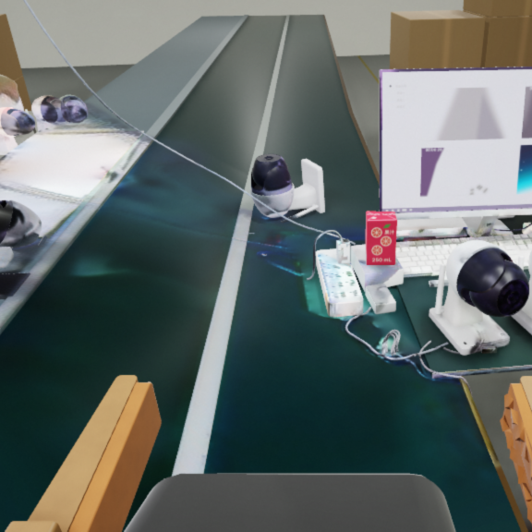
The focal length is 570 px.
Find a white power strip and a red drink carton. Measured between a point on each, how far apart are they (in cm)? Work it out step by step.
White power strip: pixel (332, 283), depth: about 122.4 cm
Red drink carton: pixel (382, 224), depth: about 121.8 cm
Gap in the image plane: about 16.4 cm
Depth gap = 122.4 - 121.8 = 0.6 cm
Distance = sqrt(gap in the image plane^2 + depth gap^2) = sqrt(16.4^2 + 0.6^2) = 16.4 cm
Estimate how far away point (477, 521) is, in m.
0.760
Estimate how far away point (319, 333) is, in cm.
112.7
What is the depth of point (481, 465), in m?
0.842
